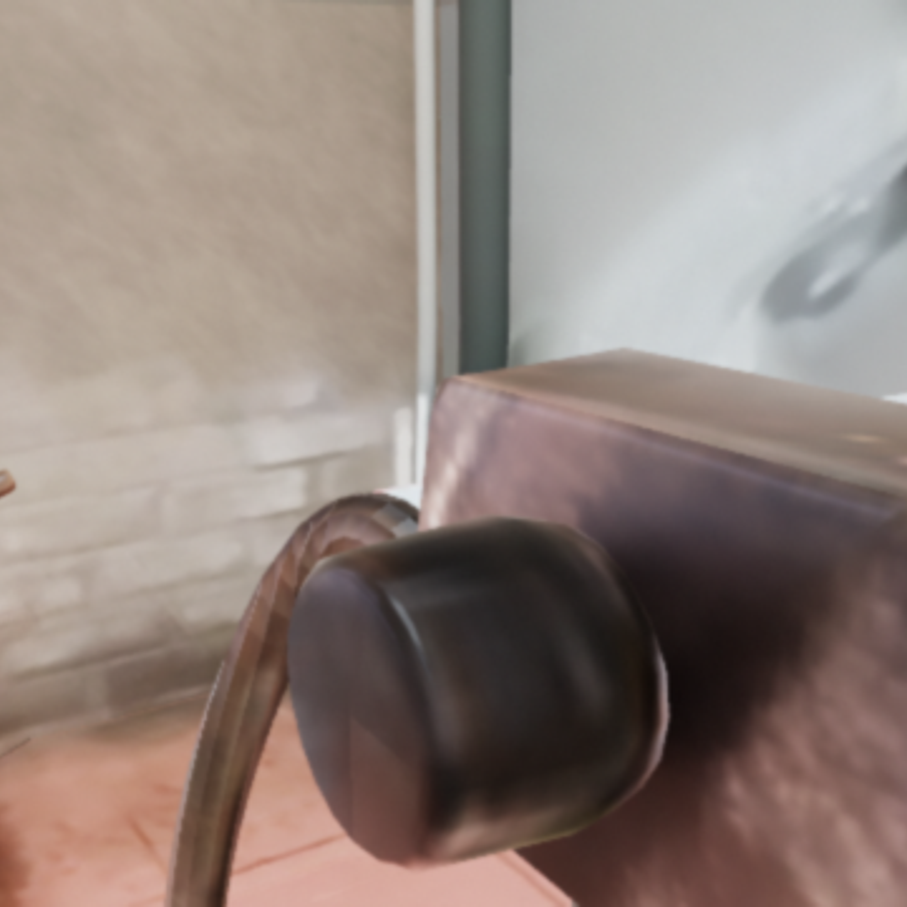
> How broad is the burner knob?
The burner knob: about 1.7 inches.
